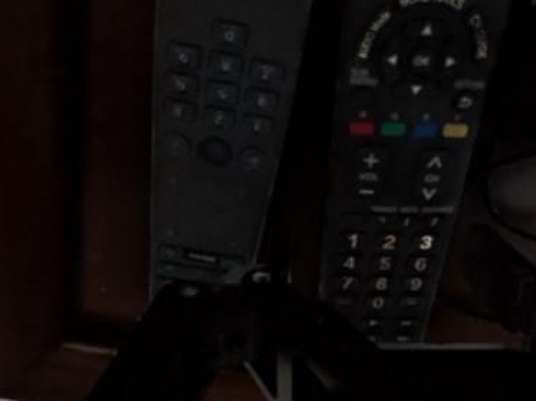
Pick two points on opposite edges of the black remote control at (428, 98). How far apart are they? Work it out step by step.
Actual span ≈ 5.0 cm
Edge pixels: (337, 75), (481, 112)
Span in the image = √((481 - 337)² + (112 - 75)²) = 149 px
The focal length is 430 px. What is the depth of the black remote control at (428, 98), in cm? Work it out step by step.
Depth = focal length × actual span / span in the image = 430 × 5.0 / 149 = 14.4 cm
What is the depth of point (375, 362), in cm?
7.7
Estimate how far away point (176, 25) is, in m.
0.129
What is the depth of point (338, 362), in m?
0.077
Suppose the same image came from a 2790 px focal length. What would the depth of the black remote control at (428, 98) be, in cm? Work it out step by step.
Depth = focal length × actual span / span in the image = 2790 × 5.0 / 149 = 93.6 cm
